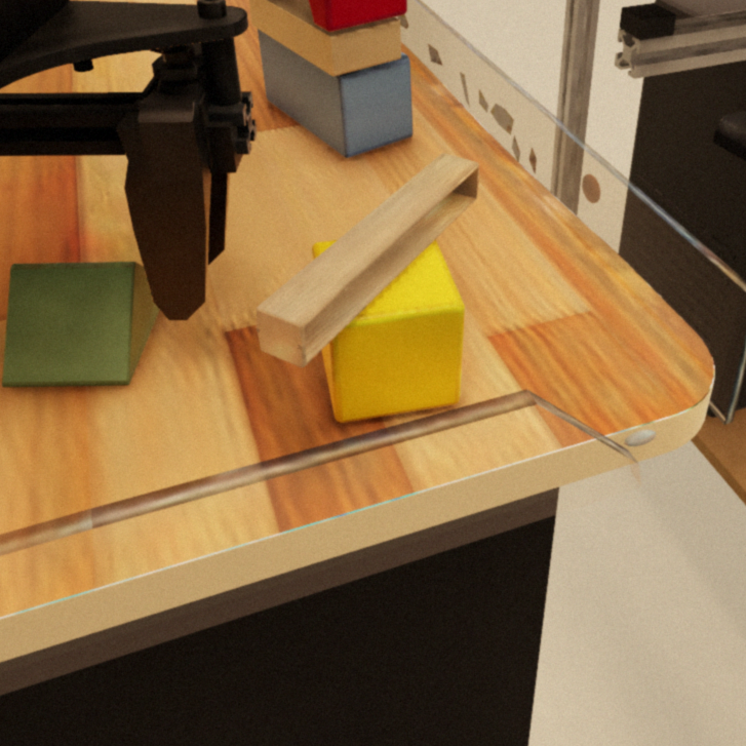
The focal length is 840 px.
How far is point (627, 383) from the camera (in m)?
0.189
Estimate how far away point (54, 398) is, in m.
0.188
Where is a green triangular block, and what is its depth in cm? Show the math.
Pixel: (47, 320)
Edges: (79, 262), (81, 385)
Size in the image = √((81 − 79)² + (385 − 262)²) = 123 px
Physical size ≈ 2.8 cm
Depth = focal length × physical size ÷ size in the image = 840 × 2.8 ÷ 123 = 19.1 cm
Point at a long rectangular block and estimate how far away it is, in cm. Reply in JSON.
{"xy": [328, 288], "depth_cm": 15.2}
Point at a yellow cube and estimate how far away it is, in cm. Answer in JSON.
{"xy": [393, 338], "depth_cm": 16.7}
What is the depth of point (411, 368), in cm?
17.3
